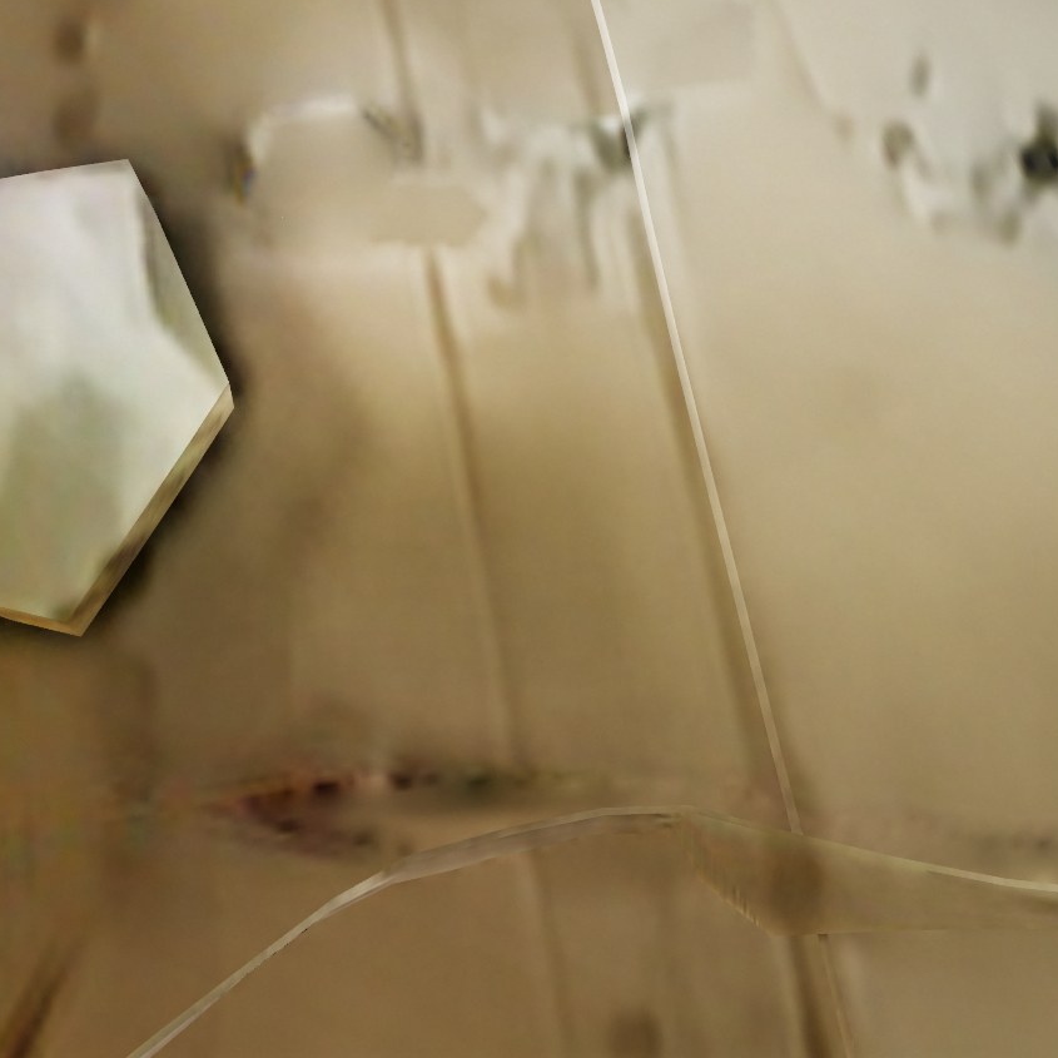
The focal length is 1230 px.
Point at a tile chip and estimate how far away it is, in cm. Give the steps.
Pixel: (69, 393)
Edges: (37, 172), (81, 634)
Apparent size = sqrt((81 - 37)**2 + (634 - 172)**2) = 464 px
Physical size ~ 5.5 cm
Depth = focal length * physical size / apparent size = 1230 * 5.5 / 464 = 14.6 cm
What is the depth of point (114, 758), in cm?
13.6
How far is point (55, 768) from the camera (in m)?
0.135
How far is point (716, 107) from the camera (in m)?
0.169
